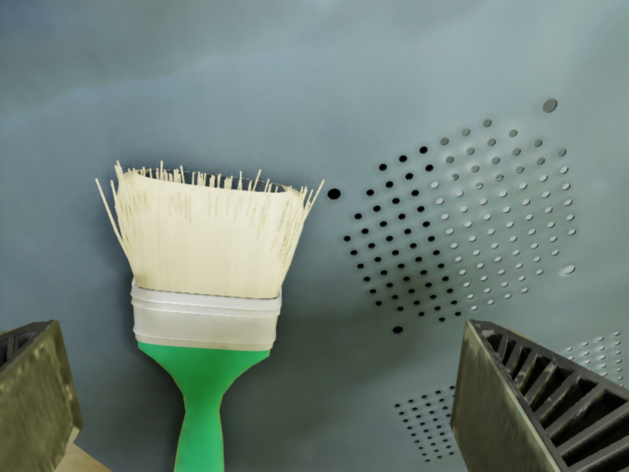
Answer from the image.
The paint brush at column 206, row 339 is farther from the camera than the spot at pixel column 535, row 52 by 3.9 cm.
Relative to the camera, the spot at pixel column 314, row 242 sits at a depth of 16.7 cm.
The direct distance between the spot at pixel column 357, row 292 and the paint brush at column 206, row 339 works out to 6.0 cm.
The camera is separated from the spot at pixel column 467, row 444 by 8.8 cm.
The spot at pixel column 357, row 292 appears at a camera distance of 18.2 cm.
